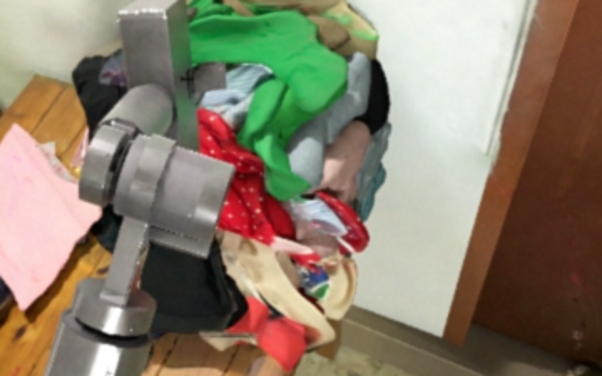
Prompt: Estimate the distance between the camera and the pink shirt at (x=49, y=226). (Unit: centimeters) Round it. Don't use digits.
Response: one hundred nine centimetres

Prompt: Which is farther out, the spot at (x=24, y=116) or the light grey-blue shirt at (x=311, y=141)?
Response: the spot at (x=24, y=116)

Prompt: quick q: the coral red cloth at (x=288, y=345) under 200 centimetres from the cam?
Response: yes

